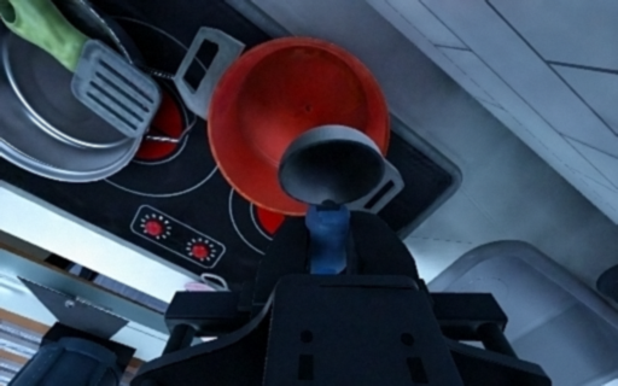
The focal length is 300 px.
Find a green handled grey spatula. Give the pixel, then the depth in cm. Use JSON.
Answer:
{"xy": [44, 24], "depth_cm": 13.7}

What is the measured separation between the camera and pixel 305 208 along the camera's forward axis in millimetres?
163

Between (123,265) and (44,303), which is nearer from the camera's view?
(123,265)

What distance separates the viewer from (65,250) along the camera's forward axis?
0.24 metres

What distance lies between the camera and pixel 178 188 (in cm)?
20.4

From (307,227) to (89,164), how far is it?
0.464 ft

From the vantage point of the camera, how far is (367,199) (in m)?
0.16

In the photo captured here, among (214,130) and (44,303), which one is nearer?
(214,130)

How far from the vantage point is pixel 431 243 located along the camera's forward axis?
0.23m

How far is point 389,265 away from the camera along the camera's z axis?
9.0cm

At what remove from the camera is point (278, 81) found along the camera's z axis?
0.17 metres

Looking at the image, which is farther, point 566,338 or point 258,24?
point 566,338

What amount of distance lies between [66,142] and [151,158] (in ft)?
0.16

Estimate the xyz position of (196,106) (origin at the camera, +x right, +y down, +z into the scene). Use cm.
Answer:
(-5.1, -3.9, 13.6)

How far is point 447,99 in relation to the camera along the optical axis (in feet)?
0.58

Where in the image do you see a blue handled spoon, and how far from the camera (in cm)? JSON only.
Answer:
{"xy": [312, 162], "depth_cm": 11.4}

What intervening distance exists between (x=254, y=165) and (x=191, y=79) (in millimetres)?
60

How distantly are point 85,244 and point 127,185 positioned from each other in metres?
0.07

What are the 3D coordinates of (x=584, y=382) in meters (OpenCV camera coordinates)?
(0.281, 0.194, 0.308)
